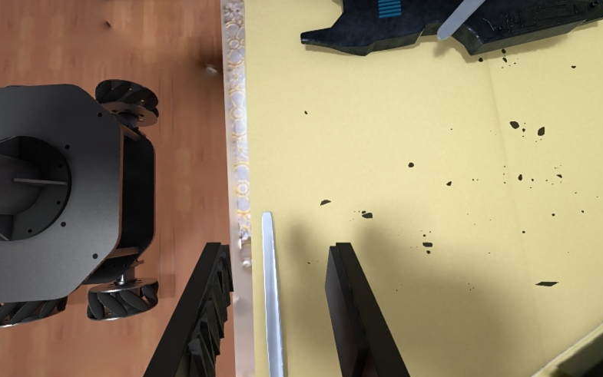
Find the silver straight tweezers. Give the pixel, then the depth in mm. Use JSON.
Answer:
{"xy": [274, 316], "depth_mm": 177}

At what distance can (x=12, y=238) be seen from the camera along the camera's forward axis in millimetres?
484

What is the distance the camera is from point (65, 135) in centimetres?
54.3

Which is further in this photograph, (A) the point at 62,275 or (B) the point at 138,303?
(B) the point at 138,303

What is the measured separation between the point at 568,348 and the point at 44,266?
84.5 centimetres

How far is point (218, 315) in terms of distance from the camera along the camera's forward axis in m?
0.086

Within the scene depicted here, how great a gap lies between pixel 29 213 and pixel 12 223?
1.65 inches

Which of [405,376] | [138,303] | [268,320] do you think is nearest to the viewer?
[405,376]

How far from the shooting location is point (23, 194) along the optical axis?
470mm

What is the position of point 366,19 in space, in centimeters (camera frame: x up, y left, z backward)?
(13.7, -5.0, -20.9)

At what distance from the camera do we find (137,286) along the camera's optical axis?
2.119 ft

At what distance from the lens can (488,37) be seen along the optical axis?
0.677 ft

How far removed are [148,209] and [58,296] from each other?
281 millimetres

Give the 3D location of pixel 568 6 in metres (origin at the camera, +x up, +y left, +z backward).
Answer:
(0.136, -0.199, -0.208)

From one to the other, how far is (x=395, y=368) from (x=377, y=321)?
0.043 ft

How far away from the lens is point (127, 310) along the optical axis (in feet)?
2.137

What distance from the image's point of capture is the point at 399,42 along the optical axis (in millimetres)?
219

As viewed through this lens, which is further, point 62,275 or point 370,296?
point 62,275
